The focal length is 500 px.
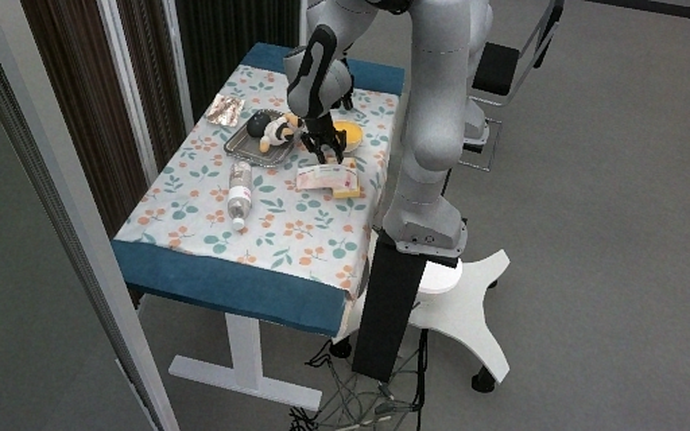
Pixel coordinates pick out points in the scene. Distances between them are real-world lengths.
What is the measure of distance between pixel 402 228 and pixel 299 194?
1.063 feet

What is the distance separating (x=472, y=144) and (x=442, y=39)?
0.740 metres

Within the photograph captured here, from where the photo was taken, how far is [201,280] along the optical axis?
1.173 meters

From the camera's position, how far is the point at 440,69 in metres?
0.942

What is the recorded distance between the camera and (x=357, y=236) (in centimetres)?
130.6

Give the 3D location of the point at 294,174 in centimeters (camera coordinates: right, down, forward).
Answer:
(-14.6, -11.9, 145.6)

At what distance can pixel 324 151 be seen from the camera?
154.2 cm

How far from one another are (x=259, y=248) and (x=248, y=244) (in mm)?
30

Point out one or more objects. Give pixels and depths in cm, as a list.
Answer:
- clear plastic bottle [237, 171]: 135.7 cm

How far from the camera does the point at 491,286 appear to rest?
211.1 cm

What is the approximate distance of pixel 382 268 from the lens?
137.4 centimetres

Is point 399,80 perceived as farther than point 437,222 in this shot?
Yes

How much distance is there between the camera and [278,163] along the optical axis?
4.784 ft

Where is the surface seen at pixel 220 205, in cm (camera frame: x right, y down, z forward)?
(-33.4, -2.7, 134.5)

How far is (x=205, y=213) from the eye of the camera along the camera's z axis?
1319mm

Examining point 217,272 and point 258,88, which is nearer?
point 217,272

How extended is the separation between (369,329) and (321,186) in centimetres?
50.4

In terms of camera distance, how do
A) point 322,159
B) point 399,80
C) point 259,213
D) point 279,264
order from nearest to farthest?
point 279,264 → point 259,213 → point 322,159 → point 399,80
